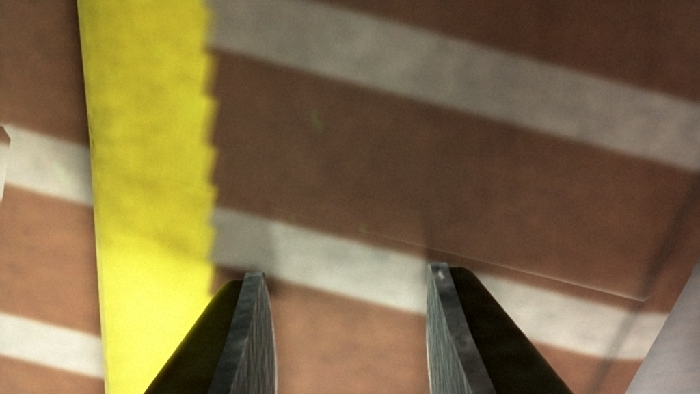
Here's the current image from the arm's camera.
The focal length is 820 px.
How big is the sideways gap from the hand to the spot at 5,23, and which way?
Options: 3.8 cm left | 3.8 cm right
3.8 cm left
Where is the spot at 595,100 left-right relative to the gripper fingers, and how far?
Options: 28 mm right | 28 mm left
28 mm right
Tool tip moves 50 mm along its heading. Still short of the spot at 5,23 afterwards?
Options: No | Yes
No
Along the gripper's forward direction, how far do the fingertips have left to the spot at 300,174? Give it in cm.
1.2 cm
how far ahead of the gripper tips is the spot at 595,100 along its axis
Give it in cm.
1.3 cm
